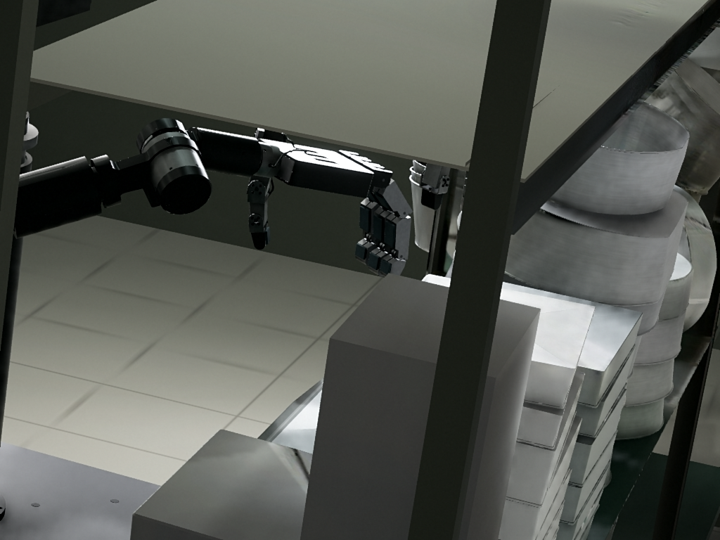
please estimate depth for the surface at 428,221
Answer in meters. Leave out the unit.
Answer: 3.89
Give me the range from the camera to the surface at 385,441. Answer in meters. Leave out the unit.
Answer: 1.95
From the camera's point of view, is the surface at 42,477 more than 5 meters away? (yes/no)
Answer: no
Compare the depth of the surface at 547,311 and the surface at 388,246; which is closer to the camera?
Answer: surface at 547,311
